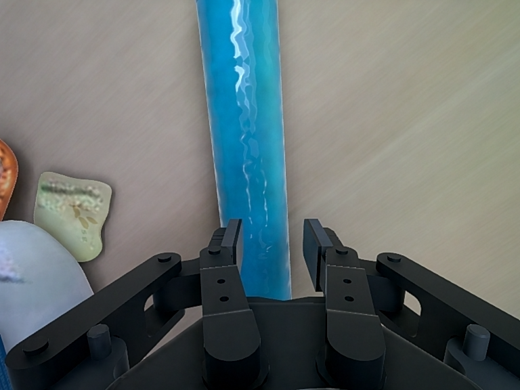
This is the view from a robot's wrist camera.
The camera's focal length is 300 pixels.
Should you shift left or right to be lined up with the surface at (x=177, y=14)? left
Ignoring left-right and up-down, how far ahead of the fingers along the gripper's axis is the surface at (x=177, y=14), in millimeters? 68
I'm aiming for the surface at (x=485, y=145): left or right from here? right
Along the gripper's pointing direction, would the surface at (x=485, y=145) lie beyond a 33 millimetres advance? Yes or no? yes
How far must I push the gripper forward so the fingertips line up with the surface at (x=105, y=49), in millimeters? 68
In which direction and by how much should the end effector translate sideways to align with the surface at (x=105, y=49), in millimeters? left 107
